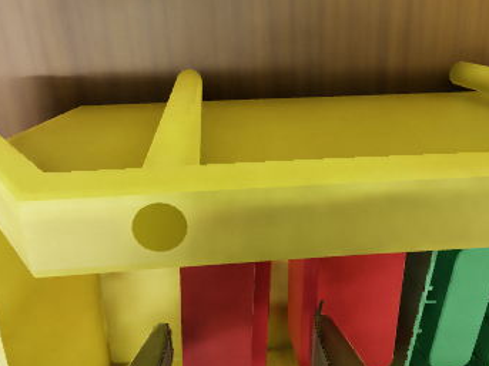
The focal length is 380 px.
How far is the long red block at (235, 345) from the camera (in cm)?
10.4
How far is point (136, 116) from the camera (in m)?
0.099
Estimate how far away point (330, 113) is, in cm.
9.8
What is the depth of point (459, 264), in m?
0.110
